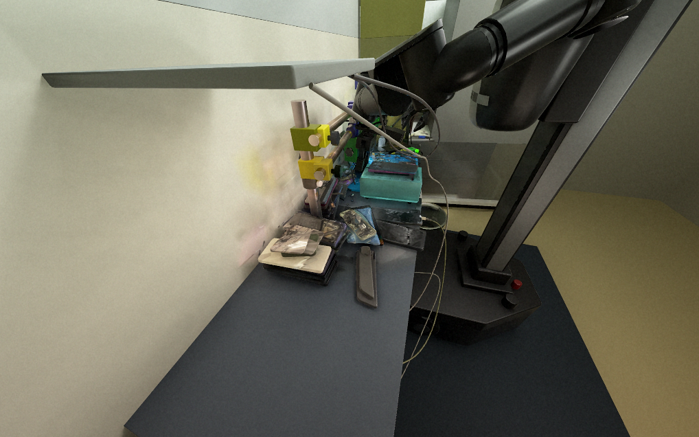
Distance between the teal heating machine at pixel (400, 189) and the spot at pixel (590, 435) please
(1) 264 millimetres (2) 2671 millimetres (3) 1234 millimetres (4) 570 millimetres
3
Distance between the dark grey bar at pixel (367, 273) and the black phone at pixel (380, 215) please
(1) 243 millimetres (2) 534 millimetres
1
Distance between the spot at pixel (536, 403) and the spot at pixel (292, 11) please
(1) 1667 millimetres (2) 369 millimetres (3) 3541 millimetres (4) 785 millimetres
1
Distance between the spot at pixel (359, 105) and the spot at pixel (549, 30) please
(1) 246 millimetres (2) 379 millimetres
2
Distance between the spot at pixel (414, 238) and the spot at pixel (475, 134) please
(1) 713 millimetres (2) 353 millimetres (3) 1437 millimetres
3
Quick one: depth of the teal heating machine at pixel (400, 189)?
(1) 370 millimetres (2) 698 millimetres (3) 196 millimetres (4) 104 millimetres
2
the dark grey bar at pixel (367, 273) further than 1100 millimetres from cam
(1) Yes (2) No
2
